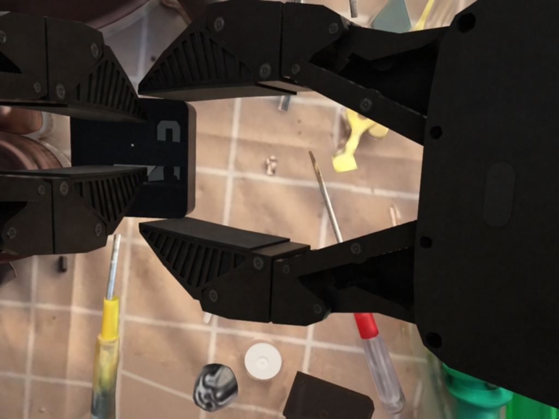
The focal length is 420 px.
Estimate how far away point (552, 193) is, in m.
0.08
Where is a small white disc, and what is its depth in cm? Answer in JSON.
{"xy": [260, 357], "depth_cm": 21.7}
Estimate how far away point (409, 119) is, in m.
0.11
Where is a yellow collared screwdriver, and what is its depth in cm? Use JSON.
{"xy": [109, 320], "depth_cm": 21.0}
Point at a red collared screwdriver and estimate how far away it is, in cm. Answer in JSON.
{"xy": [376, 345], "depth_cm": 20.2}
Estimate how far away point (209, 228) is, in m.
0.18
